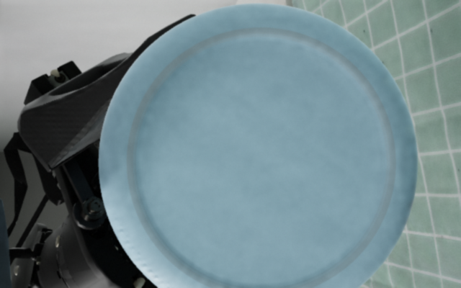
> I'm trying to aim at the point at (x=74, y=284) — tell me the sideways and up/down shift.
78 mm to the left, then 77 mm down.
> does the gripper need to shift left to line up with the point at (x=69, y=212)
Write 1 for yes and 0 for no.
1
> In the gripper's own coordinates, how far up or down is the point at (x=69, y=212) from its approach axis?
35 mm down.
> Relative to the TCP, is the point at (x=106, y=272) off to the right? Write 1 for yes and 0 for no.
0
